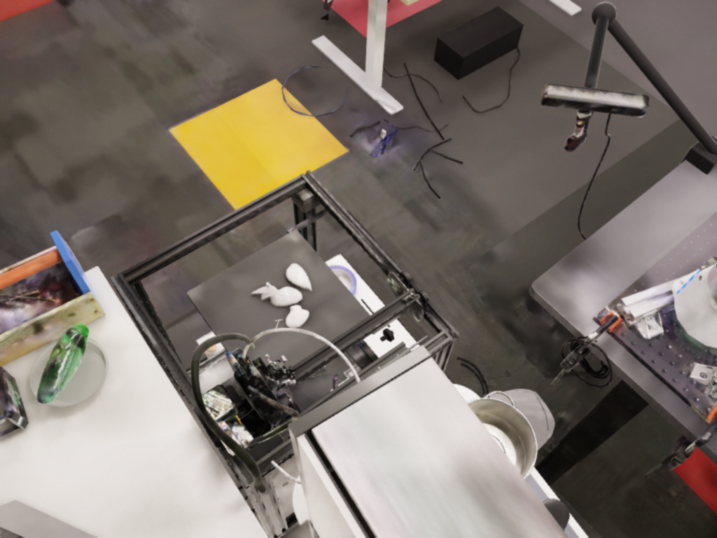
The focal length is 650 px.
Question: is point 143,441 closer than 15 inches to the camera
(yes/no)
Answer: no

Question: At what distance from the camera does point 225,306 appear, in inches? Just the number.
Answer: 43.2

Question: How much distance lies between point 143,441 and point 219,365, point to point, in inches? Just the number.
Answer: 21.6

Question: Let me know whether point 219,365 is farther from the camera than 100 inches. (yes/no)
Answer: no

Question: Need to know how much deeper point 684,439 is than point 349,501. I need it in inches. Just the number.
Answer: 24.7

